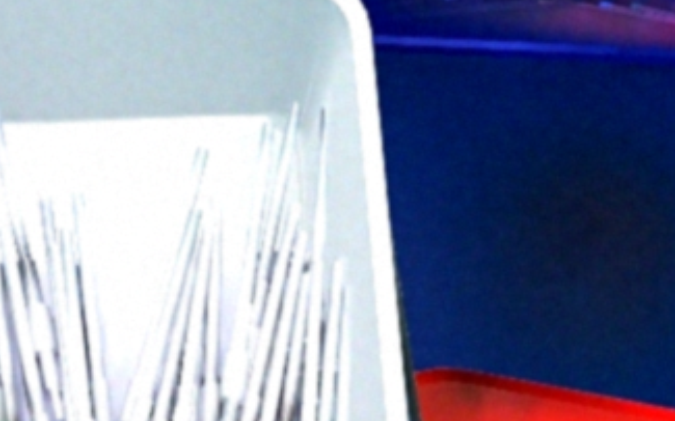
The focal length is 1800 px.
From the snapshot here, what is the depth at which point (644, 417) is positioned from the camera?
31.98 inches

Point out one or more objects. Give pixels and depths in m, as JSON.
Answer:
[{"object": "pins", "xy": [264, 345], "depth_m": 0.475}]

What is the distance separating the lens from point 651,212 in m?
1.378

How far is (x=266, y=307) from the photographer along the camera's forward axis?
0.480 meters

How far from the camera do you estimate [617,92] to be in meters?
1.420

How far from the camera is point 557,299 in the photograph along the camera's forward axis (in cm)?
134.3

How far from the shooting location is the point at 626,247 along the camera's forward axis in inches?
53.70

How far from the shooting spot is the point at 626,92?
1421 mm

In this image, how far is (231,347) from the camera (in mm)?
471
